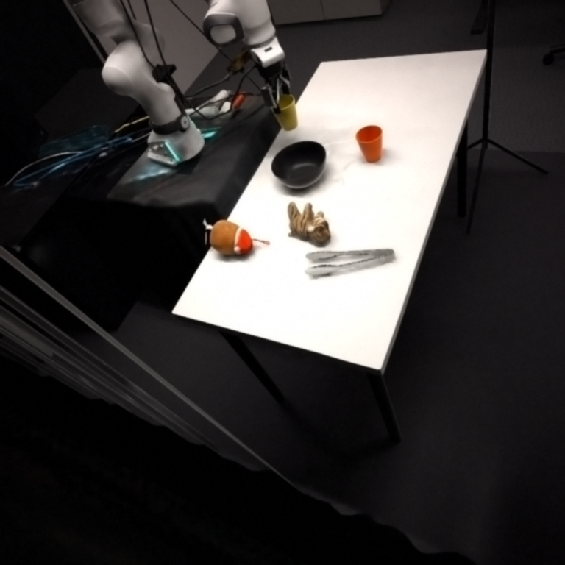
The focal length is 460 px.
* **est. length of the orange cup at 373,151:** 0.10 metres
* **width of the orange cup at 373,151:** 0.07 metres
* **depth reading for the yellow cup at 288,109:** 1.38 metres
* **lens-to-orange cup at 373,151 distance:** 1.33 metres
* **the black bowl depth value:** 1.45 metres
